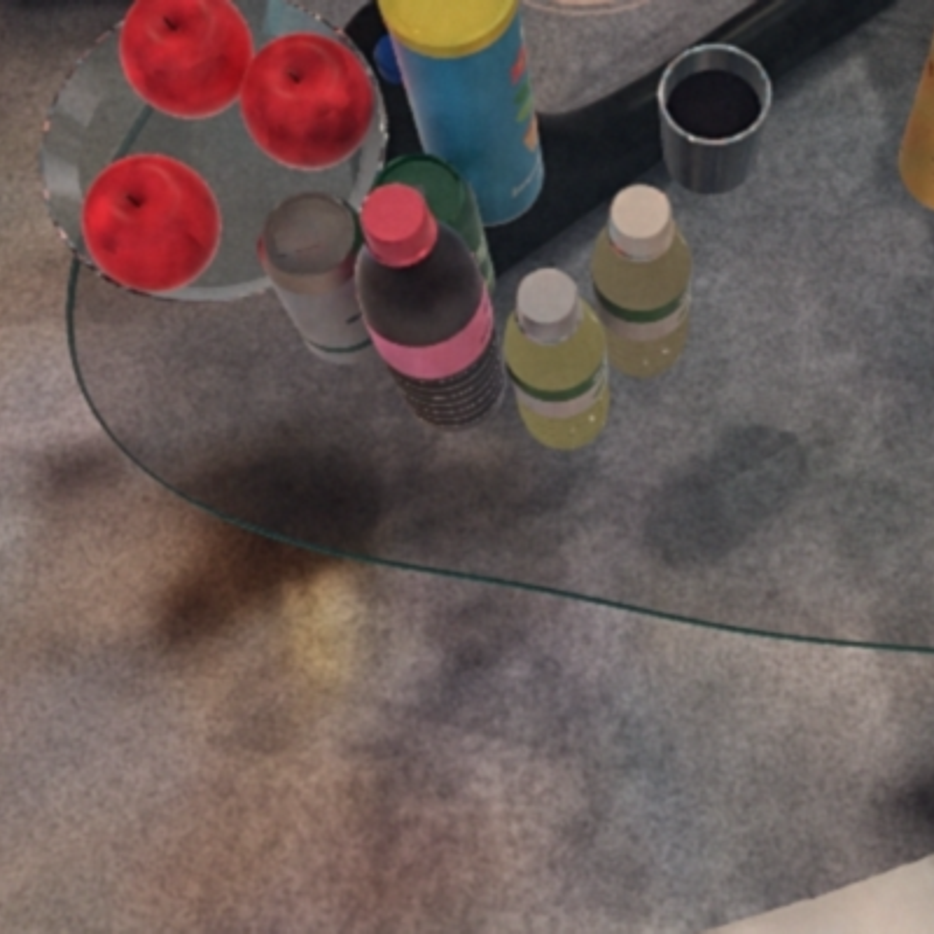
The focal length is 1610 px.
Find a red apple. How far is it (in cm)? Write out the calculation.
Location: (281, 99)
Opposite edges: (307, 32), (307, 170)
Apparent size = 170 - 32 = 138 px
Actual size ≈ 7.7 cm
Depth = focal length · actual size / apparent size = 1610 · 7.7 / 138 = 89.8 cm
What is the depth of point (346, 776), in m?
1.243
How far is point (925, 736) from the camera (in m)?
1.227
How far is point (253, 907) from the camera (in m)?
1.219
